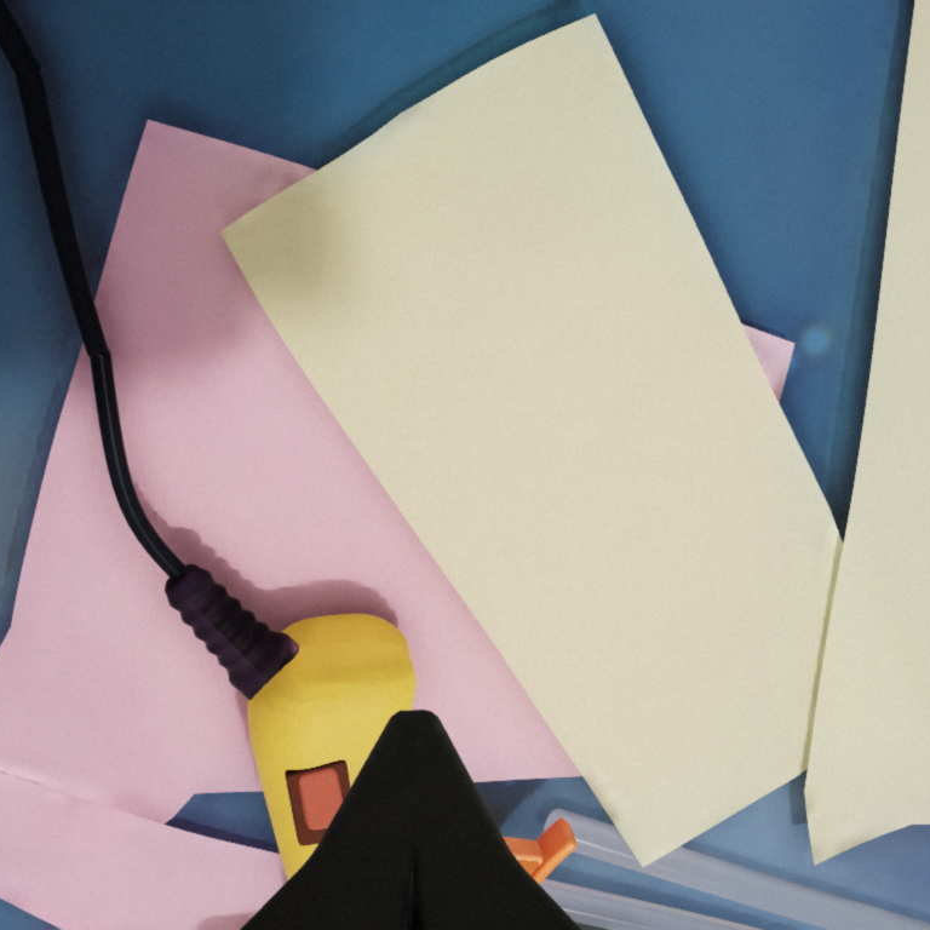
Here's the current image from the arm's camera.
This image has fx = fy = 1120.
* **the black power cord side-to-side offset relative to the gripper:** 52 mm to the left
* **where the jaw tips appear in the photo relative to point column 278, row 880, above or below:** Above
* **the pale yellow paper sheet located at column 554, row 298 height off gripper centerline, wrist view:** 26 mm up
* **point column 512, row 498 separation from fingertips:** 73 mm
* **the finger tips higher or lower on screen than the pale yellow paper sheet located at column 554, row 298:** Lower
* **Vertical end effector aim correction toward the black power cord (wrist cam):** Up
